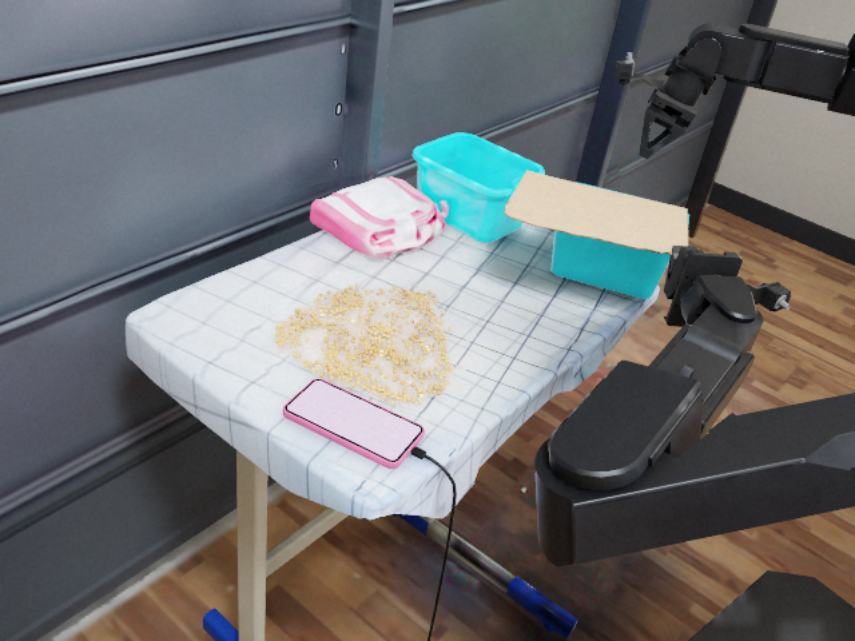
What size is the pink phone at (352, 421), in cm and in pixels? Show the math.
Physical size ≈ 15.6 cm
Edges: (294, 395), (411, 449)
Size in the image = √((411 - 294)² + (449 - 395)²) = 129 px
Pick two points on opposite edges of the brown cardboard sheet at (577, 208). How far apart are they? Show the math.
Physical size ≈ 23.7 cm
Edges: (513, 193), (687, 235)
Size in the image = √((687 - 513)² + (235 - 193)²) = 179 px
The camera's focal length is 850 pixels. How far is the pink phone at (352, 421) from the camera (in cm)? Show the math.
Distance = focal length × physical size / size in the image = 850 × 15.6 / 129 = 102.8 cm
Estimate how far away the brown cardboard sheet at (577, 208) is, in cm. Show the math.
Distance = focal length × physical size / size in the image = 850 × 23.7 / 179 = 112.5 cm
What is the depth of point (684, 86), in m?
1.254
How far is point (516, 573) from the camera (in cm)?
178.5
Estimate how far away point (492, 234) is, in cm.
135.1
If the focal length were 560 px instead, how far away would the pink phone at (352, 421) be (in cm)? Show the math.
Distance = focal length × physical size / size in the image = 560 × 15.6 / 129 = 67.7 cm
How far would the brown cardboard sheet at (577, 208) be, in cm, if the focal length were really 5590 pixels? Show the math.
Distance = focal length × physical size / size in the image = 5590 × 23.7 / 179 = 740.1 cm
